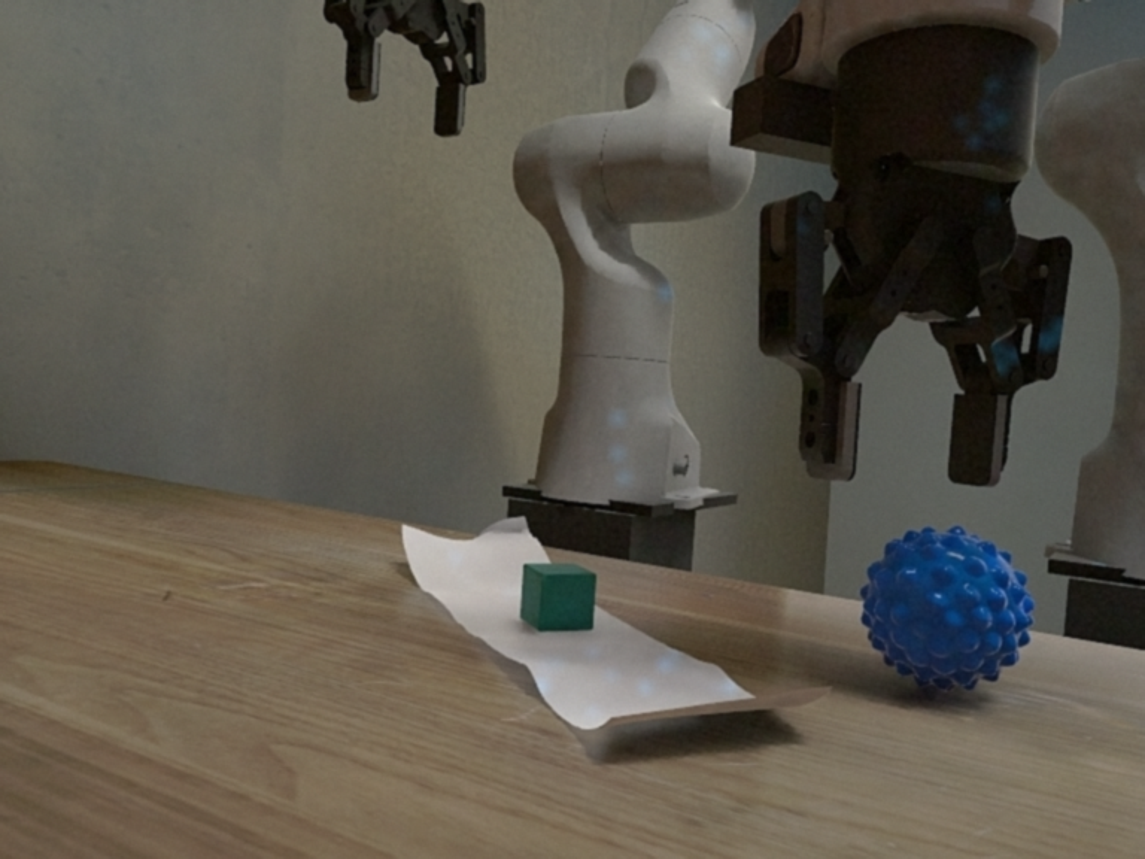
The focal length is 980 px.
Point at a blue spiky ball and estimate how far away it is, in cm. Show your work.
Pixel: (931, 582)
Endpoints: (910, 675), (983, 541)
Apparent span = sqrt((983 - 910)**2 + (675 - 541)**2) = 153 px
Physical span ~ 5.9 cm
Depth = focal length * physical span / apparent span = 980 * 5.9 / 153 = 37.8 cm
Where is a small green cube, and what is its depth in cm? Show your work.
Pixel: (547, 610)
Endpoints: (521, 598), (594, 598)
Apparent span = 594 - 521 = 73 px
Physical span ~ 3.4 cm
Depth = focal length * physical span / apparent span = 980 * 3.4 / 73 = 45.6 cm
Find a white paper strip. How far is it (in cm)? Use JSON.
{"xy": [474, 592], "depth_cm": 50.2}
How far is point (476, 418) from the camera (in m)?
1.618
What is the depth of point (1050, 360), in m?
0.399
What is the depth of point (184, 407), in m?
1.155
